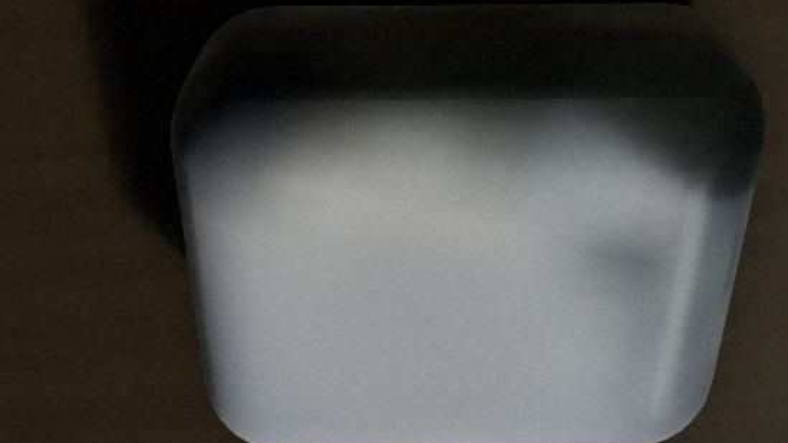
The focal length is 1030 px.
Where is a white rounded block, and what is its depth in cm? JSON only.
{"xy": [583, 188], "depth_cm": 10.6}
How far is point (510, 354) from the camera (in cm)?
11.8
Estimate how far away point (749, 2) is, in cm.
12.6
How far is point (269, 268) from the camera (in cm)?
11.1
